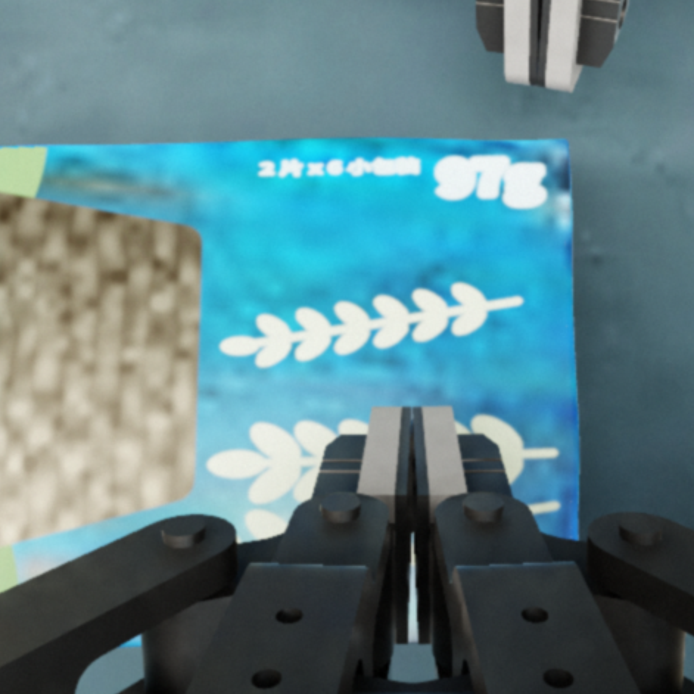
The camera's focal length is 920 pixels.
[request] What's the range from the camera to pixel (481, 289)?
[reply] Pixel (481, 289) is at a depth of 7.0 inches.
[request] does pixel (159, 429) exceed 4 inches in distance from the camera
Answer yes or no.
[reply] Yes
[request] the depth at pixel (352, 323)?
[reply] Looking through the camera, pixel (352, 323) is about 7.1 inches away.
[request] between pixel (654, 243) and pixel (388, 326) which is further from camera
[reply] Comparing how far pixel (654, 243) and pixel (388, 326) are from the camera, the farther is pixel (654, 243).
